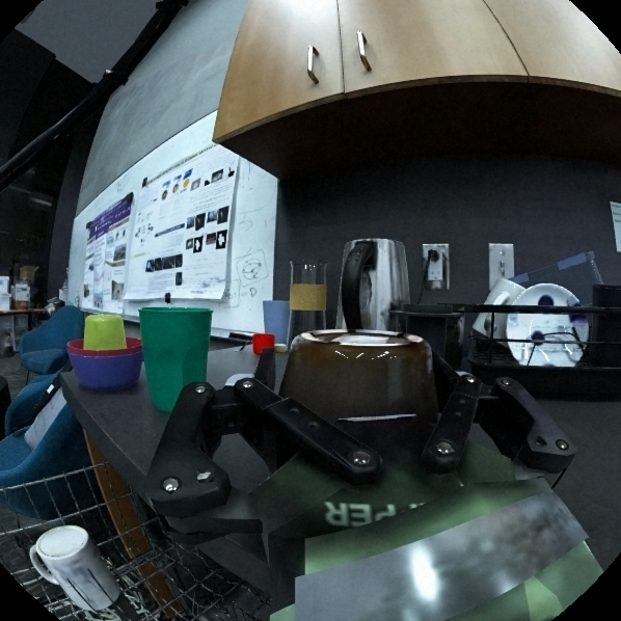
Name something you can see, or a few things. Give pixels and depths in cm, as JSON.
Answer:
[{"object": "green cup", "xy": [171, 343], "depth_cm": 24.7}, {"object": "dishwasher rack", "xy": [154, 532], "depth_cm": 30.2}, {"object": "cabinet", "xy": [289, 6], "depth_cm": 44.2}]

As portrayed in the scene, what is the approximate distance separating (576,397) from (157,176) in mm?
2089

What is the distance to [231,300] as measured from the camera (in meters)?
1.127

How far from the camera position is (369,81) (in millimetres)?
369

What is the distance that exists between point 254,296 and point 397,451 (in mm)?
1023

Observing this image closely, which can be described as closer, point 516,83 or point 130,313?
point 516,83

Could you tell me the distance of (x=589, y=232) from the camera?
1.324 ft

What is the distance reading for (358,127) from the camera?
508mm

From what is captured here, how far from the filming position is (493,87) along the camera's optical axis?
295 mm

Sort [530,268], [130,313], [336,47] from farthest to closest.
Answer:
[130,313]
[530,268]
[336,47]

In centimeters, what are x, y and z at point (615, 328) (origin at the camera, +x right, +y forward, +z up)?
(38.8, 19.6, -2.7)

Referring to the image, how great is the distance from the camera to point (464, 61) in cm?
28.2

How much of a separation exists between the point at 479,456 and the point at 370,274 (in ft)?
1.373

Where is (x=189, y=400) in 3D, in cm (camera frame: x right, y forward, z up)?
(-4.5, 9.2, -3.4)

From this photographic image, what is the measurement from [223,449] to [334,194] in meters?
0.701

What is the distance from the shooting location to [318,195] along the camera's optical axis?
754mm

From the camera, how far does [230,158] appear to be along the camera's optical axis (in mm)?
1118
